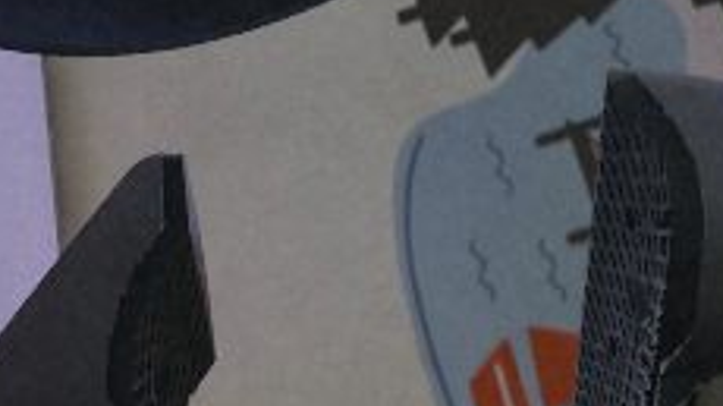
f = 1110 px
Q: Is it more than 6 cm from the camera to the point at 661,376? (Y/N)
A: Y
Q: If I'm looking through this camera, how far away is the point at 17,344? In centimeters, please. A rough figure will do. Reply in plain English.
A: Somewhere near 10 cm.
Q: Estimate the distance from the camera to the point at 627,404. In centimeters, please. A rough figure will do. Reply in plain English.
A: The camera is 11 cm from the point at 627,404.
Q: Estimate the camera's range to the point at 652,382. In centimeters, please. A rough figure will do. Reply in plain English.
A: About 9 cm from the camera.
Q: From the point at 67,45, how far is the point at 661,376? In centimeters, please. A rough figure will do. Reply in plain English.
A: Just about 16 cm.
Q: Find the depth of the point at 67,45. In centimeters, please. A rough figure will do. Reply in plain English.
A: The point at 67,45 sits about 22 cm away.
Q: I want to know how far the point at 136,388 is from the camera. In centimeters, please. A rough figure will do. Reply in plain English.
A: 10 cm from the camera.
